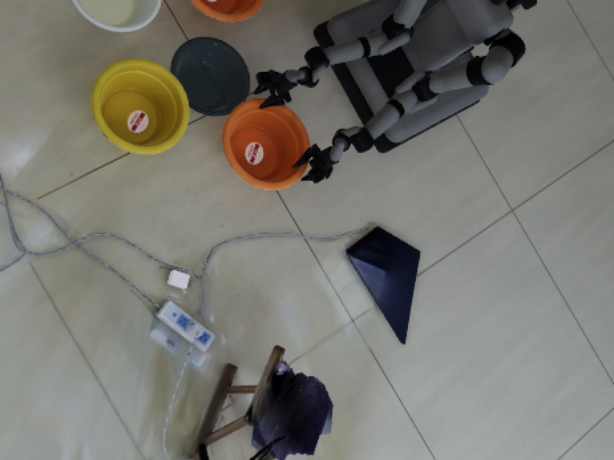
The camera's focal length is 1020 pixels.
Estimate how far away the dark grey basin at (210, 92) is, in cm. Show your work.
True span ≈ 25.8 cm
Edges: (193, 38), (231, 111)
Span in the image = sqrt((231 - 193)^2 + (111 - 38)^2) = 82 px
Distance = focal length * true span / span in the image = 1020 * 25.8 / 82 = 320.9 cm
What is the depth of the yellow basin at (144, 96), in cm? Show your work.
True span ≈ 29.8 cm
Edges: (90, 106), (188, 106)
Span in the image = 188 - 90 = 98 px
Distance = focal length * true span / span in the image = 1020 * 29.8 / 98 = 310.2 cm
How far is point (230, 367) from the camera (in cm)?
306.3
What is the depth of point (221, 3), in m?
3.40
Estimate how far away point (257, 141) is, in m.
3.33
